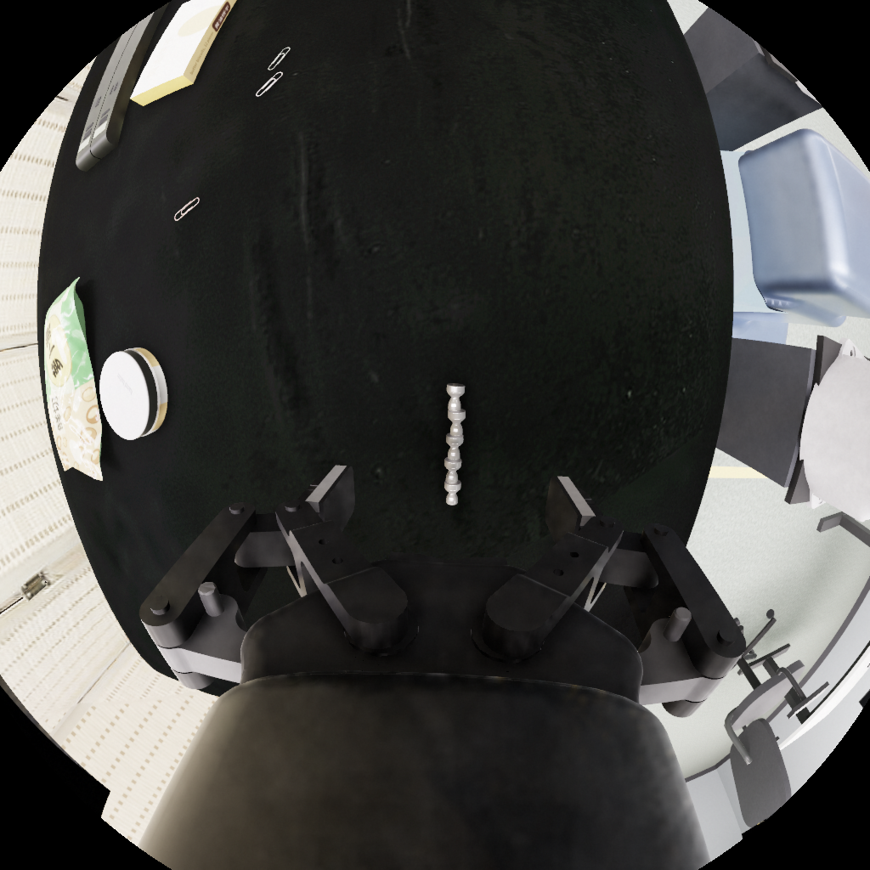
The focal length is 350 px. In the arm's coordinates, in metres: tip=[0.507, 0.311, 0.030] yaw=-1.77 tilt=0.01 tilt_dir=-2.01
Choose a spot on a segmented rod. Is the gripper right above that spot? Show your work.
Segmented rod: pixel (449, 461)
Where the gripper would land: (452, 442)
Error right in the image: about -0.002 m
Error up in the image: about -0.013 m
Image right, in the arm's axes = (cos(yaw), sin(yaw)) = (cos(-1.77), sin(-1.77)) = (-0.198, -0.980)
Image up, in the arm's axes = (-sin(yaw), cos(yaw)) = (0.980, -0.198)
Move = error right * image right + error up * image up = -0.002 * (-0.198, -0.980) + (-0.013) * (0.980, -0.198) = (-0.012, 0.005) m
Target = tip + move = (0.507, 0.311) + (-0.012, 0.005) = (0.495, 0.316) m
Distance to move = sqrt((-0.012)^2 + 0.005^2) = 0.013 m
Lined up (within 0.02 m)? 0.013 < 0.02, so yes
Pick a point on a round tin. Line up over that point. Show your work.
Round tin: pixel (147, 355)
Where the gripper would land: (452, 442)
Error right in the image: about -0.244 m
Error up in the image: about 0.060 m
Image right, in the arm's axes = (cos(yaw), sin(yaw)) = (cos(-1.77), sin(-1.77)) = (-0.198, -0.980)
Image up, in the arm's axes = (-sin(yaw), cos(yaw)) = (0.980, -0.198)
Move = error right * image right + error up * image up = -0.244 * (-0.198, -0.980) + 0.060 * (0.980, -0.198) = (0.107, 0.227) m
Target = tip + move = (0.507, 0.311) + (0.107, 0.227) = (0.614, 0.538) m
Distance to move = sqrt(0.107^2 + 0.227^2) = 0.251 m
Lined up to begin with (within 0.02 m)? 0.251 >= 0.02, so no
